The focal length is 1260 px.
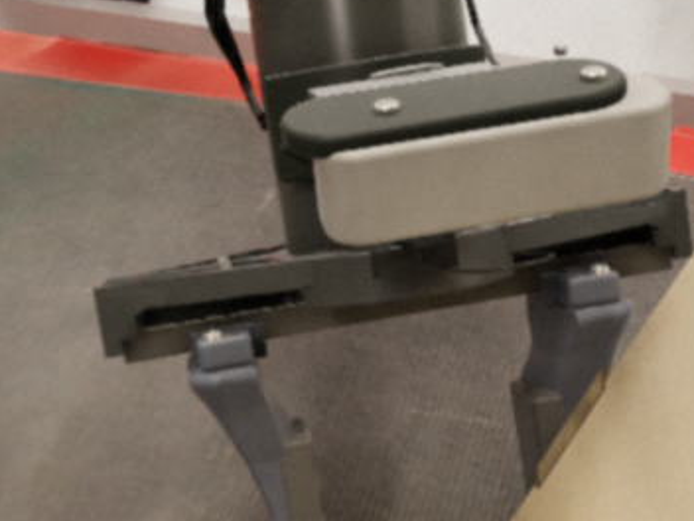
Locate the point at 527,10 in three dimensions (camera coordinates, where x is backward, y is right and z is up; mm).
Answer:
(-649, 91, 126)

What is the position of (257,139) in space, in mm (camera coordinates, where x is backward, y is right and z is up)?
(-522, -37, 50)

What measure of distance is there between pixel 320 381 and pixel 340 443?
0.088 ft

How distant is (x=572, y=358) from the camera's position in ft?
1.116

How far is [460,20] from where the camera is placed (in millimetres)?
331

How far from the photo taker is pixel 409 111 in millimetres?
261

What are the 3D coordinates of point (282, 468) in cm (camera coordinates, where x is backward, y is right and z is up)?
(-33.8, -1.7, -5.6)

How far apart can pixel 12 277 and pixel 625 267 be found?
9.41 inches

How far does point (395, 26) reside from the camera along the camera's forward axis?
1.035ft

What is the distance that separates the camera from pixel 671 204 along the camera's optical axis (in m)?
0.349

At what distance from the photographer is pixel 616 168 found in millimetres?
265

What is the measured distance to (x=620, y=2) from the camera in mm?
650

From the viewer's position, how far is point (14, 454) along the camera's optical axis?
419 mm

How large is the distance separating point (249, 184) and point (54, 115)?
0.098 metres

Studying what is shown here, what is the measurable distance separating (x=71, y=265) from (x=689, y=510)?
0.947 ft

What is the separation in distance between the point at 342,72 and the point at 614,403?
0.103 m

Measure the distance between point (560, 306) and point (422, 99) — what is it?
10.1 centimetres

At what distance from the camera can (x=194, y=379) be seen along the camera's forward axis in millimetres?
326
